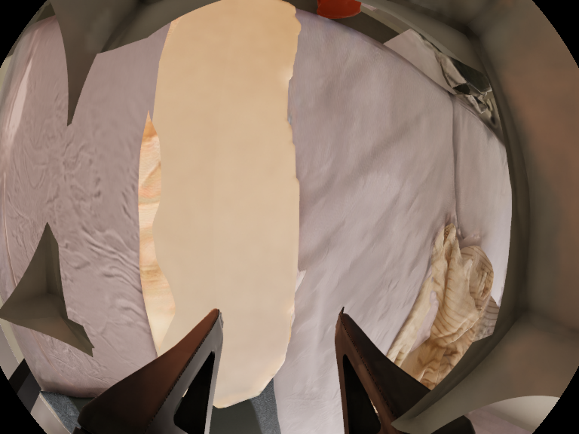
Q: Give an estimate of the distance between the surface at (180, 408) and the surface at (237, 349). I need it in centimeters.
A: ~18.1 cm.
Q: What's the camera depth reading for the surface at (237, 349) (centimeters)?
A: ~22.5 cm.
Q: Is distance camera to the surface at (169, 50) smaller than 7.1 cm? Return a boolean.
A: False
